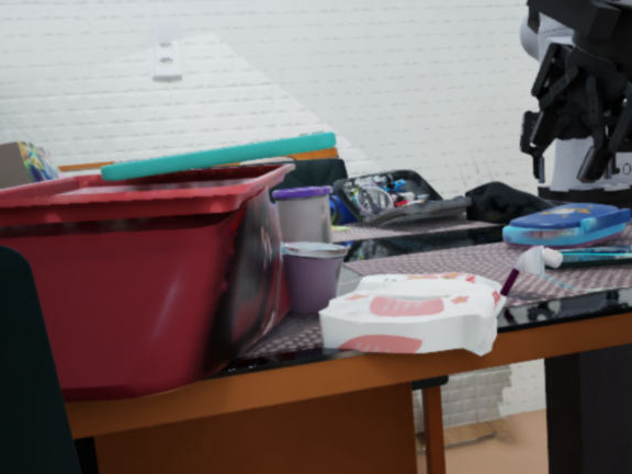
Tell me the distance between the camera and the turquoise game console located at (247, 151).
Maybe 58.3 cm.
Camera-to-red plastic container located at (45, 209) range?
That's 43.3 cm.
From where this photo was taken, how far away is the blue case located at (564, 229)?
Approximately 74.0 cm.
Between point (165, 449) and the black phone located at (622, 255), which is nearer the lens?
The closer one is the black phone located at (622, 255).
Give the depth of point (494, 333) relative to the camera.
Maybe 43.8 cm.
How much distance lies between the black phone located at (622, 255) and point (294, 224), point to point?
That's roughly 35.0 cm.
Find the depth of point (336, 401).
Its depth is about 83.4 cm.
Of the two, point (294, 224) and point (357, 182), which is closest to the camera?
The nearer one is point (294, 224).
